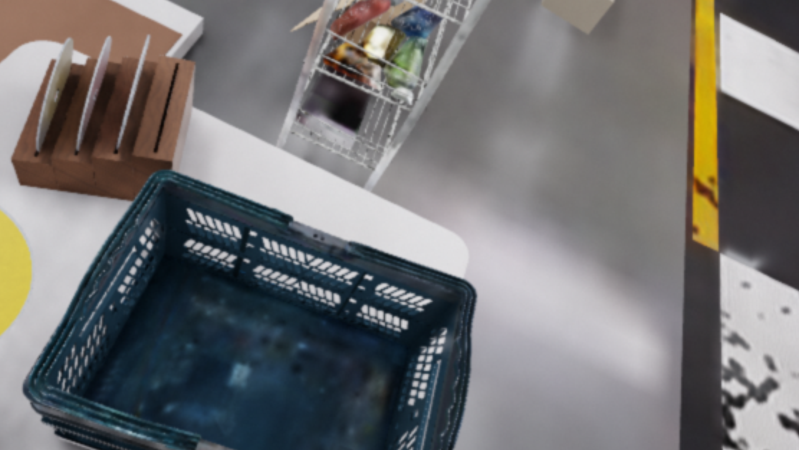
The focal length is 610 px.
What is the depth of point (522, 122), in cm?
201.4
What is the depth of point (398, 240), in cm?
74.5
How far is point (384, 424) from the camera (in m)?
0.62
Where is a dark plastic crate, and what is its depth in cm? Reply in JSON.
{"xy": [296, 393], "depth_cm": 60.8}
